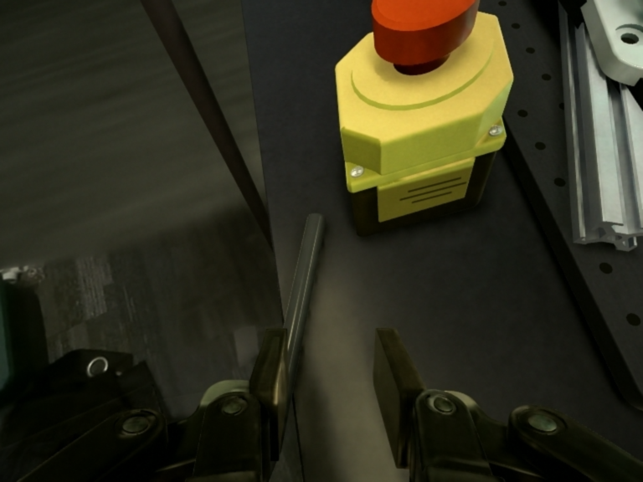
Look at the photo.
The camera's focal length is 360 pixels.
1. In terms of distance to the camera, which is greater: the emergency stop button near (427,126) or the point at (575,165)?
the point at (575,165)
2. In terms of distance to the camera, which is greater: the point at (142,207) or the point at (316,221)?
the point at (142,207)
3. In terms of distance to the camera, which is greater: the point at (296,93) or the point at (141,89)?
the point at (141,89)
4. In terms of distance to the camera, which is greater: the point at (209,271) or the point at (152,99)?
the point at (152,99)
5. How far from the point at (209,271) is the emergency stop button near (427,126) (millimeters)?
1046 millimeters
